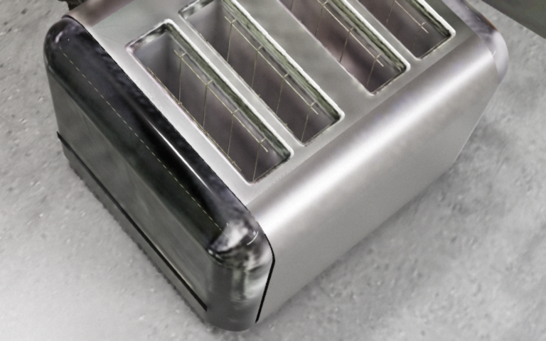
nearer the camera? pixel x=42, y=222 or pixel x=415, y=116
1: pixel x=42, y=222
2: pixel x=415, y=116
2
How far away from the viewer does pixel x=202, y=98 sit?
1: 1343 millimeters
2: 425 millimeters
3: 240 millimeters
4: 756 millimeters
4
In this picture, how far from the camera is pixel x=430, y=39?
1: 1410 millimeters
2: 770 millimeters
2
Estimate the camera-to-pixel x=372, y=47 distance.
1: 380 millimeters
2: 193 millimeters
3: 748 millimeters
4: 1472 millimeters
3
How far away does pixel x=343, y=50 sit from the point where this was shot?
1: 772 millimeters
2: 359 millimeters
1
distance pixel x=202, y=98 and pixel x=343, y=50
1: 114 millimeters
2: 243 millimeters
1
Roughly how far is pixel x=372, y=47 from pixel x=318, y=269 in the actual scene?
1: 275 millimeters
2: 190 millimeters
2
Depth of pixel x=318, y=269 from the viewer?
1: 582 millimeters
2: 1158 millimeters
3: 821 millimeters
3
